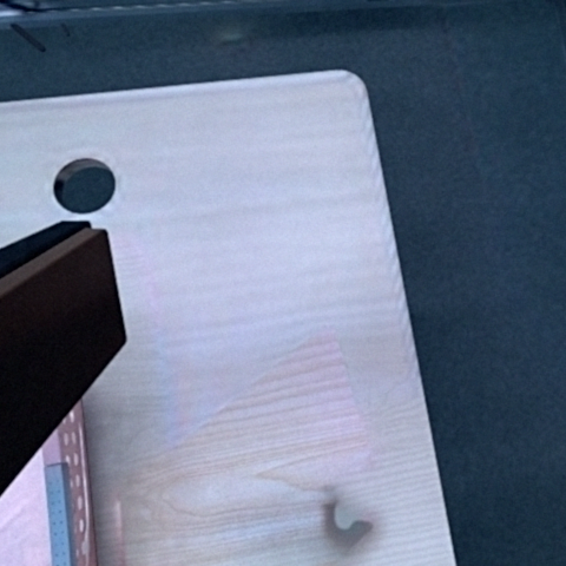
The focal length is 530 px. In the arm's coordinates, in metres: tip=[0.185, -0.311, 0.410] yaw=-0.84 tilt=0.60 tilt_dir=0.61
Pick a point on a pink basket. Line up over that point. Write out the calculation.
Pink basket: at (61, 474)
Where the gripper would land: (319, 366)
Gap right in the picture ≈ -0.156 m
Gap up in the picture ≈ -0.069 m
Picture right, in the arm's axes = (cos(yaw), sin(yaw)) = (cos(-0.84), sin(-0.84)) = (0.667, -0.745)
Picture up, in the arm's axes = (-sin(yaw), cos(yaw)) = (0.745, 0.667)
Move = gap right × picture right + gap up × picture up = -0.156 × (0.667, -0.745) + (-0.069) × (0.745, 0.667) = (-0.155, 0.070) m
Target = tip + move = (0.185, -0.311) + (-0.155, 0.070) = (0.030, -0.241) m
Distance to move = √((-0.155)² + 0.070²) = 0.170 m
Lined up before the move (within 0.02 m)? 0.170 ≥ 0.02, so no
